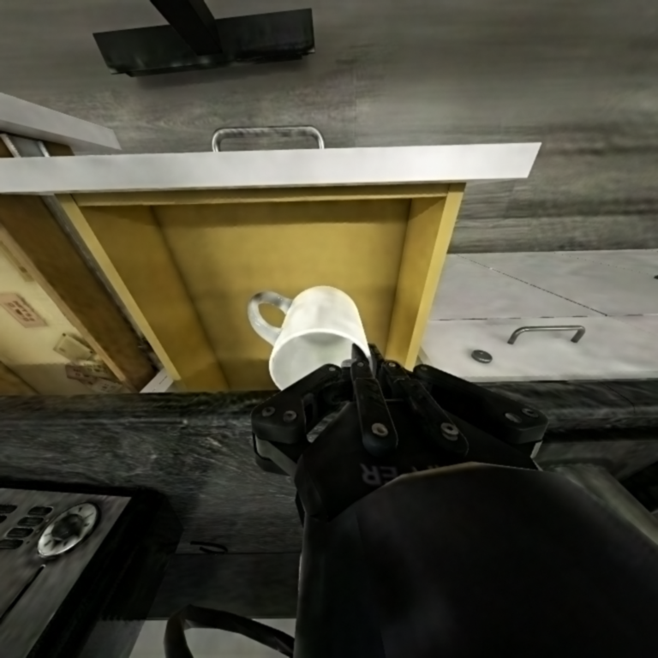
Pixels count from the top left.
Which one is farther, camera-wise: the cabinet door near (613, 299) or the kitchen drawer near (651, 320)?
cabinet door
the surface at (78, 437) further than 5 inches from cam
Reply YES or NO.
YES.
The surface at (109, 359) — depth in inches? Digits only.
10.2
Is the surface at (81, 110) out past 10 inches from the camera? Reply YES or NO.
YES.
